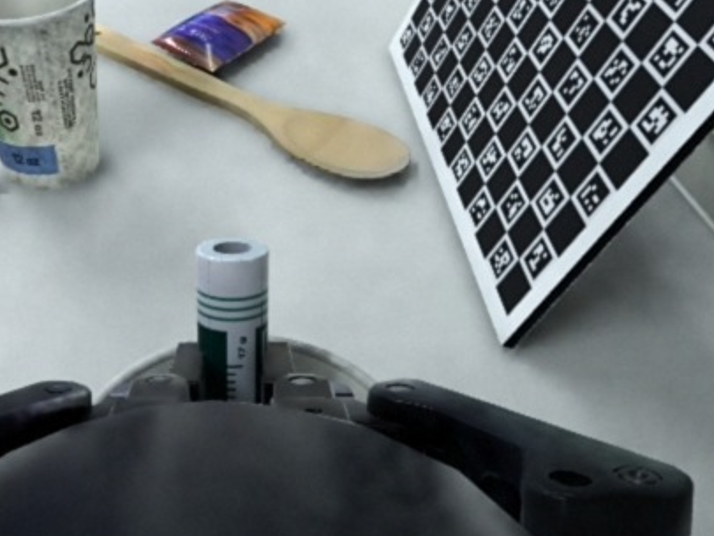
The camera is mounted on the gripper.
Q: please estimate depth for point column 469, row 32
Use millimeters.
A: Roughly 500 millimeters.
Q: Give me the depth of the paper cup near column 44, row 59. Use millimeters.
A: Roughly 390 millimeters.
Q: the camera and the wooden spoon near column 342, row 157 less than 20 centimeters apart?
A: no
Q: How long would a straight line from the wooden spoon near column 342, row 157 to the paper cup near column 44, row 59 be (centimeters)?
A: Looks like 18.8 centimeters.
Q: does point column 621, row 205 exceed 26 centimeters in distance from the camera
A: yes
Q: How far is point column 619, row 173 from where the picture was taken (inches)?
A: The depth is 13.8 inches.
